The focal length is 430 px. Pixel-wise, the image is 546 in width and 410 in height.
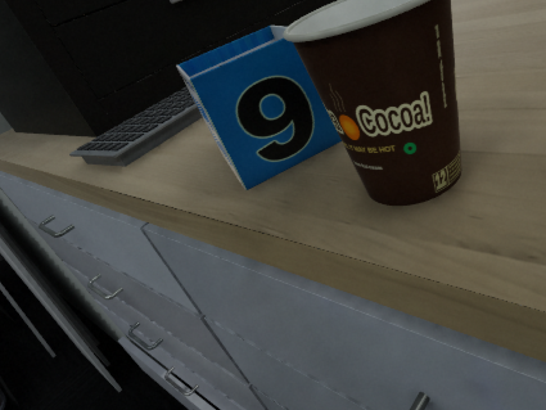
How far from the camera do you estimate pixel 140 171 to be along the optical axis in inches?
18.86

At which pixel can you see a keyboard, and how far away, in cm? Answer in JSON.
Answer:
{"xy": [132, 140], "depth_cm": 51.3}

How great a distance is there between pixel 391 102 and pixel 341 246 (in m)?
0.083

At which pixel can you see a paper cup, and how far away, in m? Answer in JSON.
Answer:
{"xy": [366, 67], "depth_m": 0.190}

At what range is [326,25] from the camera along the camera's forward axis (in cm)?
24.8

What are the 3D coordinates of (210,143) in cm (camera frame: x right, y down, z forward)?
(-6.3, -6.6, 47.1)

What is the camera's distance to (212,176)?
0.390 meters

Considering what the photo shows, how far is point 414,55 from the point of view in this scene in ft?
0.610

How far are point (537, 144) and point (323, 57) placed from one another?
0.143 m

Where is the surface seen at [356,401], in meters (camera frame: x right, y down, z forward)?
(0.074, 0.167, 0.371)

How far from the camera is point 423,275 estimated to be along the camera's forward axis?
19.2 cm

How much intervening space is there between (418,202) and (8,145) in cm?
91.5

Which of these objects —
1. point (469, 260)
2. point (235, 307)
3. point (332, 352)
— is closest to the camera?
point (469, 260)

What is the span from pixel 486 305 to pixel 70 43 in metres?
0.668

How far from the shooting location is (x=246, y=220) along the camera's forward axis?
11.88 inches

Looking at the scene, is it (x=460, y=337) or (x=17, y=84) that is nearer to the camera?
(x=460, y=337)

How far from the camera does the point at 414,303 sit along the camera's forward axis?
20.8 centimetres

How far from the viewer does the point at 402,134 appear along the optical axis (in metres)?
0.209
